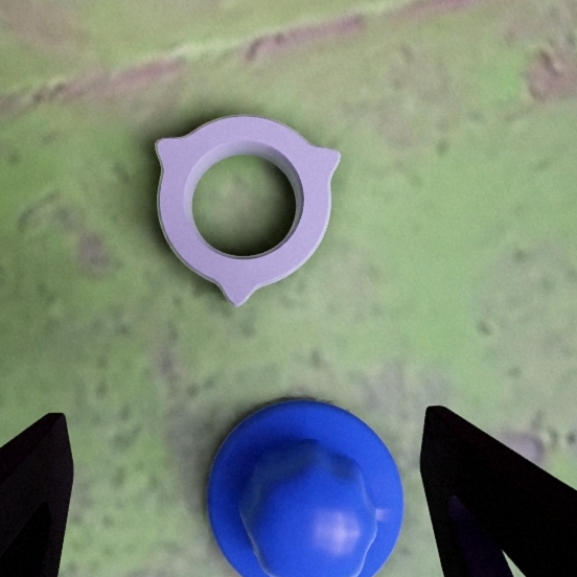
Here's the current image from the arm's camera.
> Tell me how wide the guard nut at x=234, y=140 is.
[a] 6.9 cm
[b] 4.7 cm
b
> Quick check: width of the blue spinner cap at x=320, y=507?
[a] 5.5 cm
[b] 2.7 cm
a
